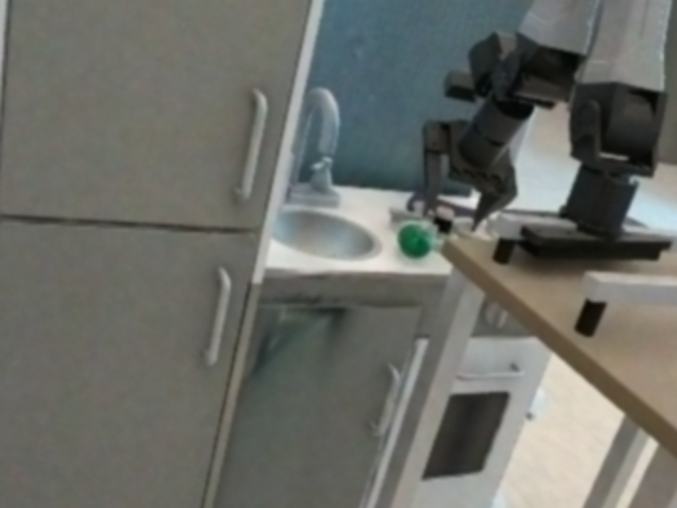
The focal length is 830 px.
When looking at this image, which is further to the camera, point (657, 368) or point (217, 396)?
point (217, 396)

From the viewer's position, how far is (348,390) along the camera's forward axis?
105.2 centimetres

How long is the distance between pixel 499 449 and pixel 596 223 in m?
0.53

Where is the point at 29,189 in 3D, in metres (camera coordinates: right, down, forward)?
(-0.282, -0.059, 0.768)

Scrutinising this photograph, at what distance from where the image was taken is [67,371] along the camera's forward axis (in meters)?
0.87

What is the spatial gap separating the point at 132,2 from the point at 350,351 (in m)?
0.48

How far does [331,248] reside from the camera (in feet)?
3.71

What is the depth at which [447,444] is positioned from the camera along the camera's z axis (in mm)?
1188

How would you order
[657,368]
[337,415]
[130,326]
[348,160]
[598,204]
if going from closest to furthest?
[657,368] → [598,204] → [130,326] → [337,415] → [348,160]

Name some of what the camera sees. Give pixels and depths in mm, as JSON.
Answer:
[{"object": "fridge door", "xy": [73, 486], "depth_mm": 932}, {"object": "cupboard door", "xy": [307, 402], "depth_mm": 1032}, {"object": "freezer door", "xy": [164, 103], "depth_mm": 785}]

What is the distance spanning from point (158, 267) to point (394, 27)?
54.7 centimetres

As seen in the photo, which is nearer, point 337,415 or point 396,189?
point 337,415

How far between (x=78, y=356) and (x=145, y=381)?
81mm

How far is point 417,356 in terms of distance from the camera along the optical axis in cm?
107.6

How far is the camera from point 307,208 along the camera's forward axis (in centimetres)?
114.1

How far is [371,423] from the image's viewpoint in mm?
1090

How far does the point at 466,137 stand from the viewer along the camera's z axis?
1051mm

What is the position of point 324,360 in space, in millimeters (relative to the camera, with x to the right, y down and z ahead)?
(-17, 131, 1013)
